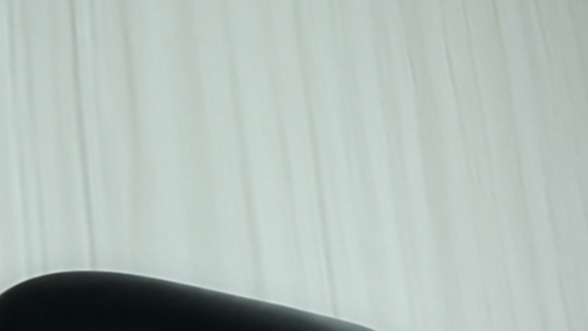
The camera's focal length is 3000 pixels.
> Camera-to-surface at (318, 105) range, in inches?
20.2 inches
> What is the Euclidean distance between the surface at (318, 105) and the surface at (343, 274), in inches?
1.3 inches
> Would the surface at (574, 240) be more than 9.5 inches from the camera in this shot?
yes
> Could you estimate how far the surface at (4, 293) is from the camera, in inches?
16.1 inches
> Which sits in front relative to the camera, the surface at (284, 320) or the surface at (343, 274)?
the surface at (284, 320)
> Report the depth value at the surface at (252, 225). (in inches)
19.1 inches
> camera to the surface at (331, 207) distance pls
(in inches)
19.8 inches
